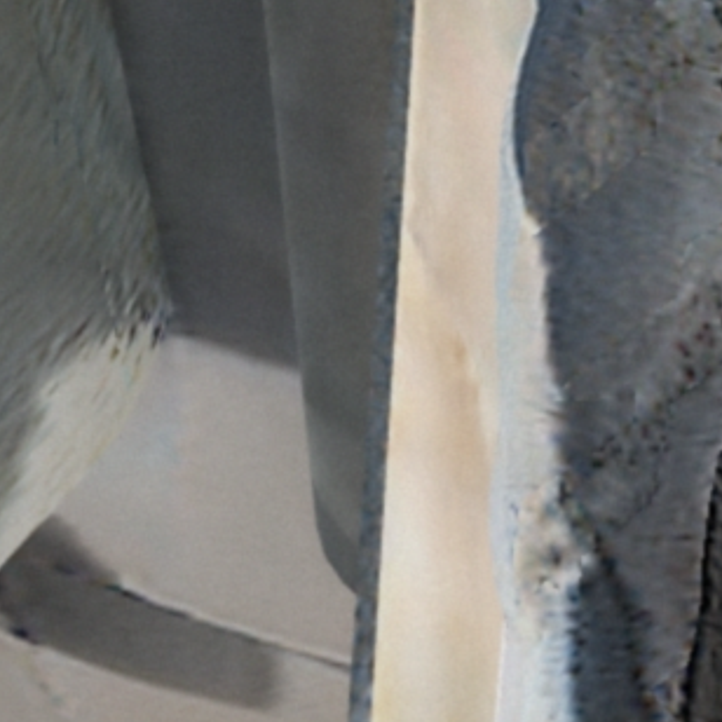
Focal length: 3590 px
Input: please estimate depth for the surface at x=573, y=697
Reply in plain English.
Output: It's about 481 mm away.
Input: please estimate depth for the surface at x=455, y=305
Reply in plain English.
Output: It's about 528 mm away.
Input: please estimate depth for the surface at x=659, y=336
Reply in plain English.
Output: It's about 498 mm away.
Input: please estimate depth for the surface at x=498, y=643
Reply in plain English.
Output: It's about 541 mm away.
Input: please estimate depth for the surface at x=425, y=348
Reply in plain English.
Output: It's about 505 mm away.
Input: please estimate depth for the surface at x=50, y=8
Reply in plain English.
Output: It's about 696 mm away.
Input: How far away does the surface at x=685, y=343 sit from the point where this was shot? Reply in plain English.
Output: I'd say 498 mm.
Input: What is the true 3D distance from the surface at x=659, y=336 to the surface at x=498, y=643? Reply in plain English.
Output: About 66 mm, straight-line.
